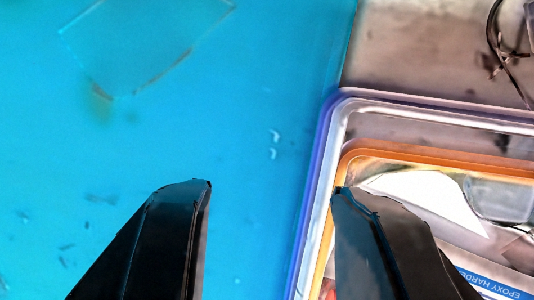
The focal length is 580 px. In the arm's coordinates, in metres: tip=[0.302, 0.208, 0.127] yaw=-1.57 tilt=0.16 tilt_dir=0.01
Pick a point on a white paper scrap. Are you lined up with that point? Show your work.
White paper scrap: pixel (438, 190)
Going straight down, the gripper lands at: (264, 128)
Offset right in the picture ≈ 0.044 m
Offset up in the picture ≈ -0.010 m
Picture right, in the arm's axes = (cos(yaw), sin(yaw)) = (cos(-1.57), sin(-1.57)) = (0.001, -1.000)
Picture up, in the arm's axes = (-sin(yaw), cos(yaw)) = (1.000, 0.001)
Move = offset right × picture right + offset up × picture up = 0.044 × (0.001, -1.000) + (-0.010) × (1.000, 0.001) = (-0.010, -0.044) m
New position = tip + move = (0.302, 0.208) + (-0.010, -0.044) = (0.292, 0.164) m
Length of the move = √((-0.010)² + (-0.044)²) = 0.045 m
Lined up (within 0.02 m)? 0.045 ≥ 0.02, so no
